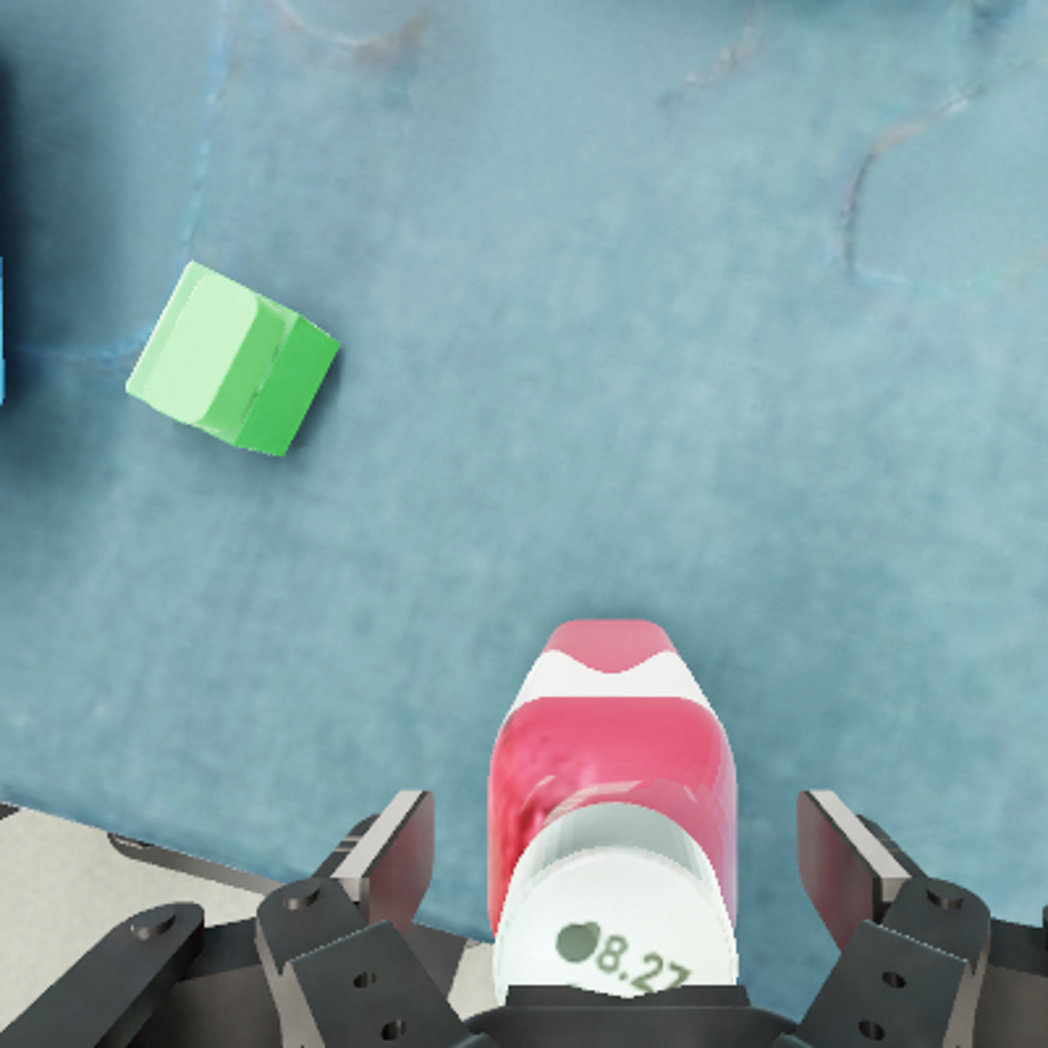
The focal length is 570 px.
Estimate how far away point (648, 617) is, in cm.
27.5
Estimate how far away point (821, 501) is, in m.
0.275
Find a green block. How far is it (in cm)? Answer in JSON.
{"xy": [221, 383], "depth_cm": 22.0}
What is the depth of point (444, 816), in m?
0.274
